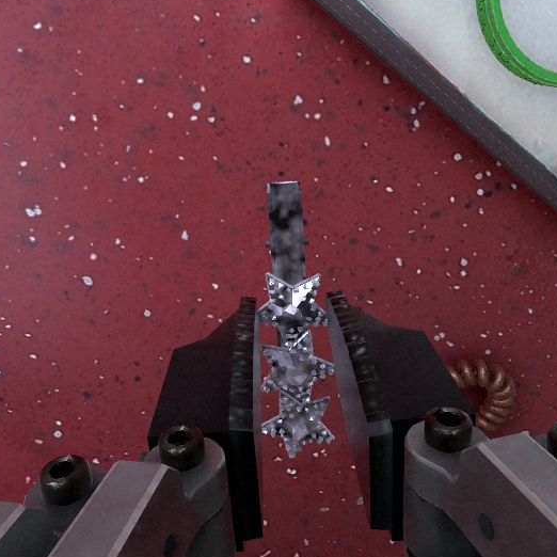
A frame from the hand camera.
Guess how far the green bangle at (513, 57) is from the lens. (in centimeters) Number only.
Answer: 22.8
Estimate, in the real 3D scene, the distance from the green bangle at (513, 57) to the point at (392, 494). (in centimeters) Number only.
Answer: 20.0
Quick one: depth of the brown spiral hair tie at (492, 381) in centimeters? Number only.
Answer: 26.6
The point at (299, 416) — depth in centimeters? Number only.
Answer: 13.9
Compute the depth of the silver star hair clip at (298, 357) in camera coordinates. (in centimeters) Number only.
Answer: 13.3
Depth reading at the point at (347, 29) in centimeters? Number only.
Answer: 22.9
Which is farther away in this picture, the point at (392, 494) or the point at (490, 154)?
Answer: point at (490, 154)
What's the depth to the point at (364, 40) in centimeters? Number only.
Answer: 22.6
